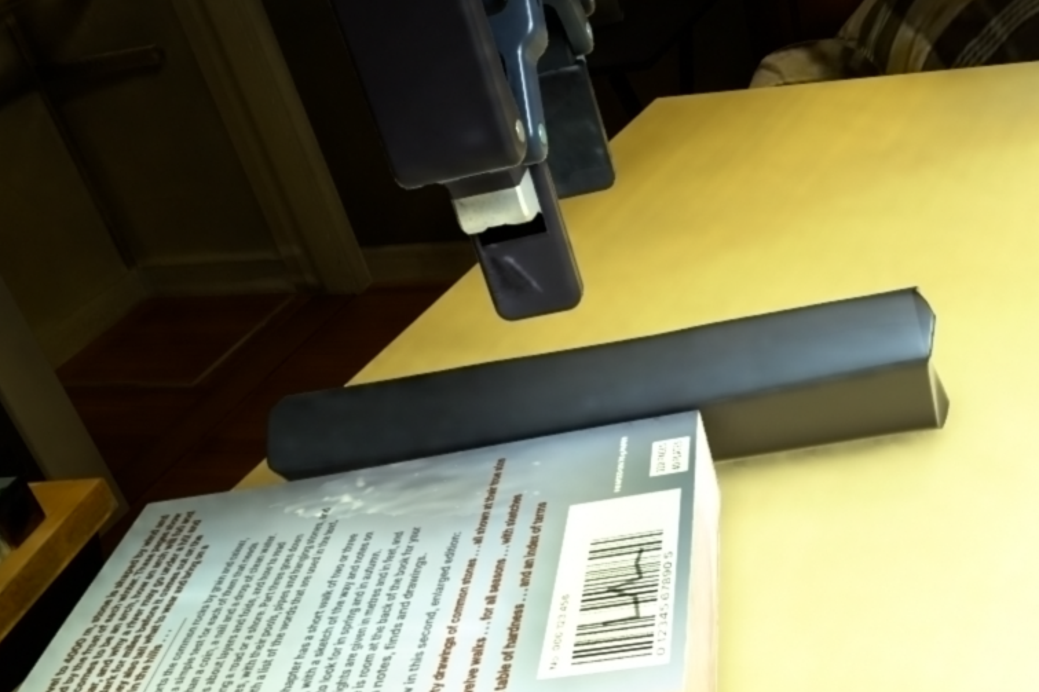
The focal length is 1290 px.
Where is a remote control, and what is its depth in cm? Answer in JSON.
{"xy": [747, 377], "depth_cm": 34.3}
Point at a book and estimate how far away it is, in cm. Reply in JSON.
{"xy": [394, 677], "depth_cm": 28.7}
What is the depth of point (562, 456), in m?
0.349
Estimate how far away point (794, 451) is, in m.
0.376
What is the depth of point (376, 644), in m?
0.298
